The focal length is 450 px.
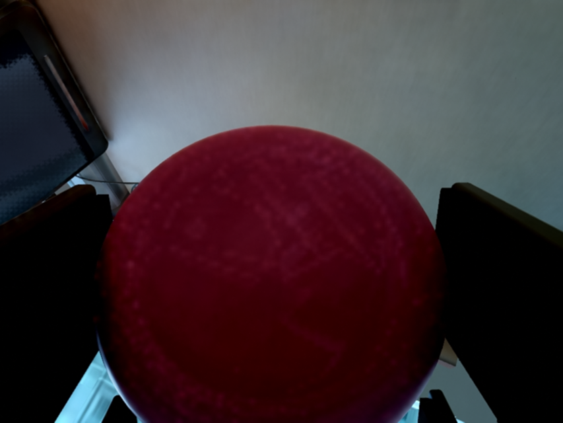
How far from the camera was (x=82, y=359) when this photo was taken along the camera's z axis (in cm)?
7.1

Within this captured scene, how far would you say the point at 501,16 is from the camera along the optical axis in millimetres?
327

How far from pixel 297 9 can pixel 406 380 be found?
15.36 inches

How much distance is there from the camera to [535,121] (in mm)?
391

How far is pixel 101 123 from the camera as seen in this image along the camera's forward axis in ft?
2.446

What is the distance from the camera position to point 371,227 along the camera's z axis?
6.7 centimetres

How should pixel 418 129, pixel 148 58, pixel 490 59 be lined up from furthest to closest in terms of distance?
pixel 148 58 → pixel 418 129 → pixel 490 59

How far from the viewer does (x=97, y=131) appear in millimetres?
748

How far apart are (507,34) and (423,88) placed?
0.283 feet

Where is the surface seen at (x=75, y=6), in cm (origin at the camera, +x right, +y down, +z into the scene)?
(-23.6, -23.4, 51.8)

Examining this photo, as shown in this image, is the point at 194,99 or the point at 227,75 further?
the point at 194,99

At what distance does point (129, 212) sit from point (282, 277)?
1.00 inches

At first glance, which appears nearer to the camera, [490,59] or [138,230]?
[138,230]

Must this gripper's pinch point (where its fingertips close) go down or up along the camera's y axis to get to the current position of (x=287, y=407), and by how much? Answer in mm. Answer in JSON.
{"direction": "down", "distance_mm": 16}

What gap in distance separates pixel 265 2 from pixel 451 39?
0.533 feet

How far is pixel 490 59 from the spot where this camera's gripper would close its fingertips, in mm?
344

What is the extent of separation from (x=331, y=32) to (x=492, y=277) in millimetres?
377

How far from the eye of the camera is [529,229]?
0.060 metres

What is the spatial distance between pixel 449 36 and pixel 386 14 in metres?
0.053

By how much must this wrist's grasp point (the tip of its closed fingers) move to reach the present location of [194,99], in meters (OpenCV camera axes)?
(-0.110, -0.150, 0.488)

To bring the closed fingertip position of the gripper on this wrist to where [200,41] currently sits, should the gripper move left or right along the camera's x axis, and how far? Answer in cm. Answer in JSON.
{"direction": "left", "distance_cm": 8.5}

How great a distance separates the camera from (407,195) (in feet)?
0.232

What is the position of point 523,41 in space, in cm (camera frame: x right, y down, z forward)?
(18.0, -12.6, 33.6)

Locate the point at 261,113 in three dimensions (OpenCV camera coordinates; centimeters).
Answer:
(-2.4, -11.7, 54.2)

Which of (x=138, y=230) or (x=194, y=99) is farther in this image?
(x=194, y=99)

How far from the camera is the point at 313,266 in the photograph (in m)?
0.065

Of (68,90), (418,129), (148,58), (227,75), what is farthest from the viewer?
(68,90)
